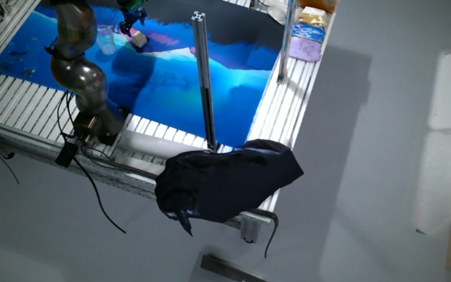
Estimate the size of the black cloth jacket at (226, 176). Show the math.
Actual size ≈ 60.2 cm
Endpoints: (158, 207), (290, 148)
Size in the image = sqrt((290 - 158)^2 + (207 - 148)^2) = 145 px
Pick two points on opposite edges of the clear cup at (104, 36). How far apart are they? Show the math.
Actual size ≈ 14.5 cm
Endpoints: (104, 25), (106, 55)
Size in the image = sqrt((106 - 104)^2 + (55 - 25)^2) = 30 px
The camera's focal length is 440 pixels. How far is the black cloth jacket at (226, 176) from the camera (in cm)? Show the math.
Distance from the camera = focal length * actual size / size in the image = 440 * 60.2 / 145 = 182.7 cm
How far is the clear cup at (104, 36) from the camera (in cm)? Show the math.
Distance from the camera = focal length * actual size / size in the image = 440 * 14.5 / 30 = 212.7 cm
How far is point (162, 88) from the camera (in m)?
2.072
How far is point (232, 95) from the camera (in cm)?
204.5
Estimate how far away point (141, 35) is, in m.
2.162
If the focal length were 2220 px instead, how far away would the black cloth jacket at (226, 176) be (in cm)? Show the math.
Distance from the camera = focal length * actual size / size in the image = 2220 * 60.2 / 145 = 921.7 cm
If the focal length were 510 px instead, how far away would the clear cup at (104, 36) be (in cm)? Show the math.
Distance from the camera = focal length * actual size / size in the image = 510 * 14.5 / 30 = 246.5 cm
